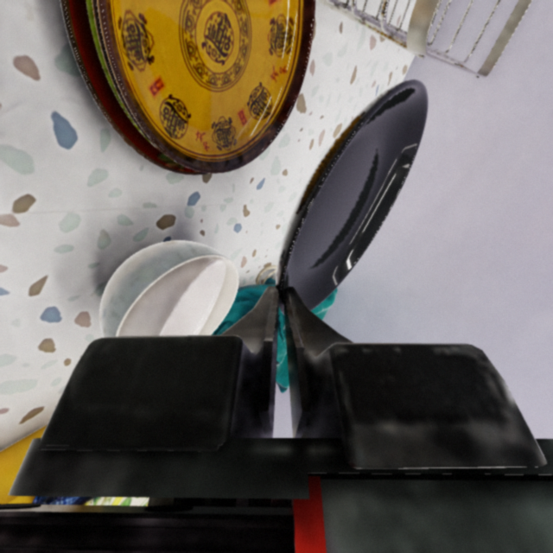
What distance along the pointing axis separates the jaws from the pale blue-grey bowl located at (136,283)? about 1.6 centimetres
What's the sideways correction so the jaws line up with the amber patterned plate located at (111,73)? left: 8.0 centimetres
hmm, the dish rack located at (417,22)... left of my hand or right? right
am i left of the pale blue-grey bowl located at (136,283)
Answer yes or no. no
